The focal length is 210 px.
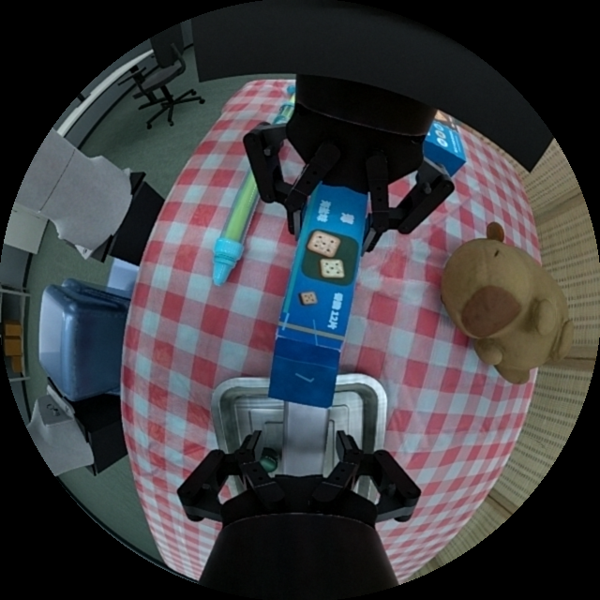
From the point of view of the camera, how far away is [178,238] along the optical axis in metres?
0.227

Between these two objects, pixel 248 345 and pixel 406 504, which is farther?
pixel 248 345

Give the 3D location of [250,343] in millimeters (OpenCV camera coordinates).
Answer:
(-52, 46, 212)

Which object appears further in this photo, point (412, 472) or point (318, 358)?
point (412, 472)

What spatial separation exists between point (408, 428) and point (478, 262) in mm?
203

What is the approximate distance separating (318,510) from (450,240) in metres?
0.310

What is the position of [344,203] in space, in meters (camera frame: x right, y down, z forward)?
(0.039, -0.085, 0.168)

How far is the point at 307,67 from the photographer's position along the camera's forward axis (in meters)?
0.024

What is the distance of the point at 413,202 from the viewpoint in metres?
0.120

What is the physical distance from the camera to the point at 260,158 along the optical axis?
110mm

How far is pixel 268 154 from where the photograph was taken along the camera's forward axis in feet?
0.349

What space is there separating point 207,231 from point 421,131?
0.775 feet

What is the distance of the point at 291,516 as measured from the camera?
1.82 inches

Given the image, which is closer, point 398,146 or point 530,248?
point 398,146

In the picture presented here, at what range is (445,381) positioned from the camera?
204 millimetres

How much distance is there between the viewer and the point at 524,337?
0.377ft

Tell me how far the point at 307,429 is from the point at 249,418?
85mm
